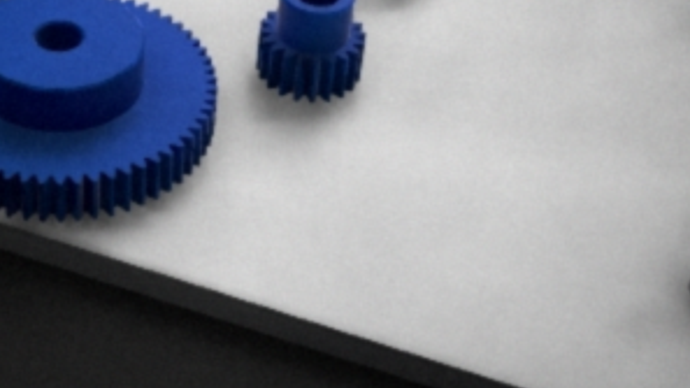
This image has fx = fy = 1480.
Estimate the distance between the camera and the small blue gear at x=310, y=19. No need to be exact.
30 cm

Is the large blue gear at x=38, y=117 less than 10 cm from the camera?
Nope

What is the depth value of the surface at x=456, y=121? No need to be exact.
31 cm

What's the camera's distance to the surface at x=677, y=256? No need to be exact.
29 cm

